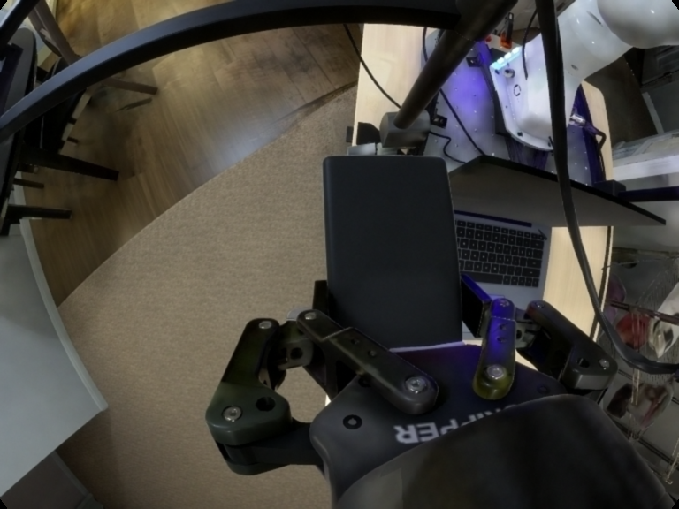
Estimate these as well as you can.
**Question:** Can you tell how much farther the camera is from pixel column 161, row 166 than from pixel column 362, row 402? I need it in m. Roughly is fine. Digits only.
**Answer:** 1.11

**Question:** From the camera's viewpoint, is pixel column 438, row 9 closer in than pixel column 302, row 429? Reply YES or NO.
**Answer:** NO.

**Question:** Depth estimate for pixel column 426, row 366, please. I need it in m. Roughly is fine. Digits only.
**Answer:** 0.09

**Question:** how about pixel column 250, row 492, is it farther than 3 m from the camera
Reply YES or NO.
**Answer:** NO.

